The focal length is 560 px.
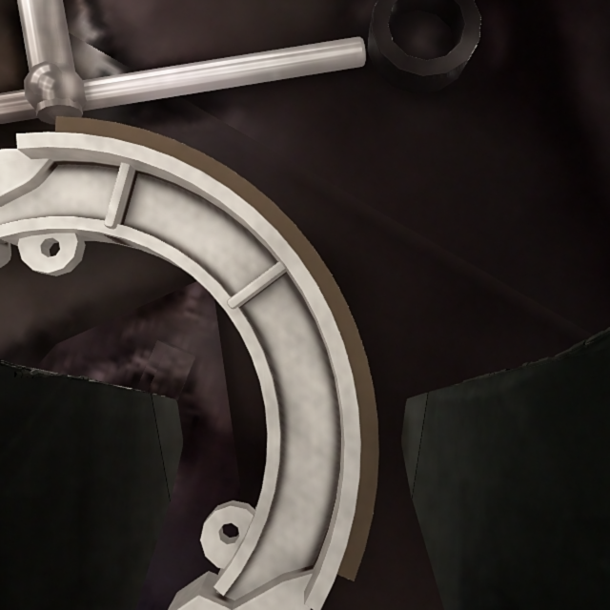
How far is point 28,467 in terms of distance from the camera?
5.4 cm

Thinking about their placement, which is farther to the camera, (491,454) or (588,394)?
(491,454)

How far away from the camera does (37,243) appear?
0.121 metres

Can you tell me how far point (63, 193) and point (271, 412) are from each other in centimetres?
6.5

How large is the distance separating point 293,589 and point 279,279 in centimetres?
6.2

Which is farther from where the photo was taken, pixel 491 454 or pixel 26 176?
pixel 26 176

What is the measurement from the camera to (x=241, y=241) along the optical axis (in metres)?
0.121

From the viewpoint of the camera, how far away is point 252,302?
0.119 m

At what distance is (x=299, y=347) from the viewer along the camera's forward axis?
4.67 inches

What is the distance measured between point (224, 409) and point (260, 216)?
46mm

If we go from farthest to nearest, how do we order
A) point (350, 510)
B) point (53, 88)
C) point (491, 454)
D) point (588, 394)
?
point (53, 88), point (350, 510), point (491, 454), point (588, 394)

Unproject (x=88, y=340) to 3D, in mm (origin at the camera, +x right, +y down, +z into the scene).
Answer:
(-50, 8, 130)

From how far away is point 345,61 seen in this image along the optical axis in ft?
0.444

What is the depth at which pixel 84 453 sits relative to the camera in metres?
0.067

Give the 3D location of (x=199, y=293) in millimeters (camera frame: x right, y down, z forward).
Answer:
(-25, -3, 132)

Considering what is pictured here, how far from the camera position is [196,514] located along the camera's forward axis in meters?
0.125

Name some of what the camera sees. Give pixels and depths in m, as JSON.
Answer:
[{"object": "off-white brake shoe", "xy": [267, 294], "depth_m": 0.120}, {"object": "t-handle wrench", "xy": [51, 84], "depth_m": 0.126}]

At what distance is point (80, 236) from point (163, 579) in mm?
77
